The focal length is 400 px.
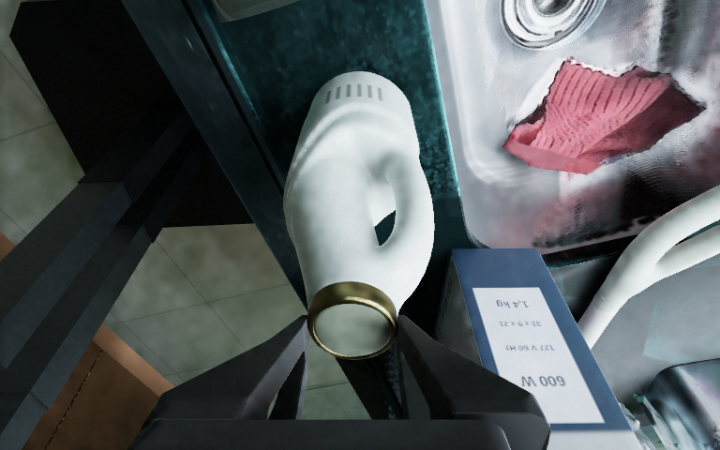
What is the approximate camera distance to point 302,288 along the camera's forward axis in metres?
0.40

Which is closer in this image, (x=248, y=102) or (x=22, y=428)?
(x=248, y=102)

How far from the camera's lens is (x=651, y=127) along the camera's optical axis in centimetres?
45.1

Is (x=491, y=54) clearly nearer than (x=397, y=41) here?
No

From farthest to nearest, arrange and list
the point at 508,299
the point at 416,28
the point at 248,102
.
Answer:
the point at 508,299 → the point at 248,102 → the point at 416,28

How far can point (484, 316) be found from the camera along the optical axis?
1.095 feet

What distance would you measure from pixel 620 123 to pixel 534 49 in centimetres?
13.3

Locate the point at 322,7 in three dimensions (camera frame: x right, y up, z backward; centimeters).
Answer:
(-2.5, 14.5, -26.6)

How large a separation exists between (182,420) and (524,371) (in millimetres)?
277

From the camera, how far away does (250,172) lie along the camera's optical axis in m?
0.32

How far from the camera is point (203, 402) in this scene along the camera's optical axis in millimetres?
80

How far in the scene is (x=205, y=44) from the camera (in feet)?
0.86

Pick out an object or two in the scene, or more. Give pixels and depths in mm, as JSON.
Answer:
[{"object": "white loop handle", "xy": [654, 261], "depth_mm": 372}, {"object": "pink cloth", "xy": [584, 98], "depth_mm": 434}]

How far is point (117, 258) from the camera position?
67.6 centimetres

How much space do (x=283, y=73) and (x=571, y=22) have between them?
12.64 inches

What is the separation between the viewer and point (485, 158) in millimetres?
505

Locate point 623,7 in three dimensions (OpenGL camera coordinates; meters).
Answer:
(0.269, 0.221, -0.406)

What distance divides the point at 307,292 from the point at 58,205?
2.202ft
